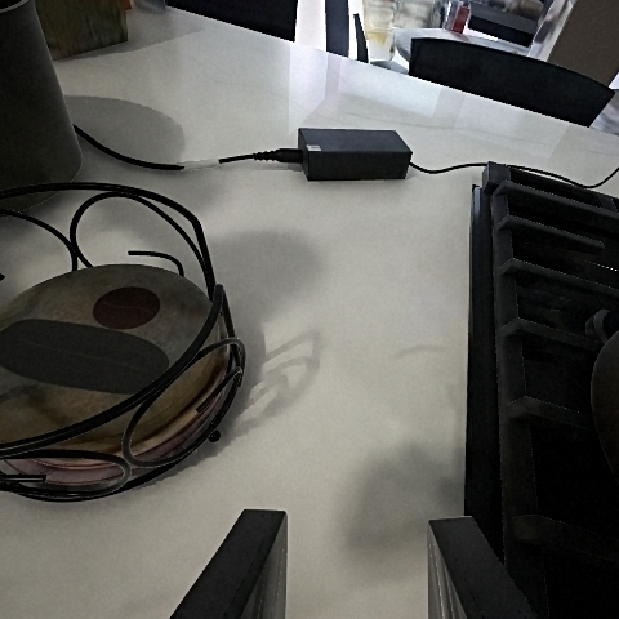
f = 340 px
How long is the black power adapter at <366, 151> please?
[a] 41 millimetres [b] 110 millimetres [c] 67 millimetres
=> b
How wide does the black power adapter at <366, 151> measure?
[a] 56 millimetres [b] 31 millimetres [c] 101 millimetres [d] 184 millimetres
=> a
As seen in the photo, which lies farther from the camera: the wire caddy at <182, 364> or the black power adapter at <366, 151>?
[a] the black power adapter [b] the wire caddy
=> a
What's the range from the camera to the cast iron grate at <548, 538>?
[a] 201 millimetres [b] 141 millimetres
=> b
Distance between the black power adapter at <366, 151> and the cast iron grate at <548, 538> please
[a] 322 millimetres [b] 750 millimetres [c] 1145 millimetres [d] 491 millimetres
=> a
